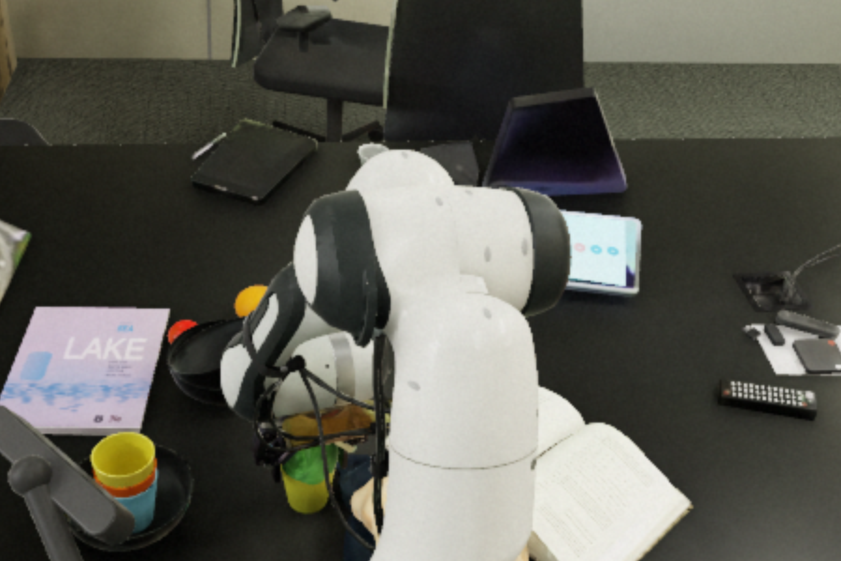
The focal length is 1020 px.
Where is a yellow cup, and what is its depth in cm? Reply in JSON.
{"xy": [314, 502], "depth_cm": 141.0}
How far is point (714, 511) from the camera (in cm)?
151.3
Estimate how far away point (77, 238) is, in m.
1.870
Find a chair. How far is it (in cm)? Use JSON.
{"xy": [342, 73], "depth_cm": 308.0}
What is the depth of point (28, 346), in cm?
161.4
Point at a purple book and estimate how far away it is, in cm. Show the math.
Position in the image: (62, 348)
Endpoints: (11, 369), (154, 372)
Size in pixels = sqrt((154 - 11)^2 + (372 - 369)^2) = 143 px
Real size ≈ 21.5 cm
Distance = focal length * real size / size in pixels = 1020 * 21.5 / 143 = 153.4 cm
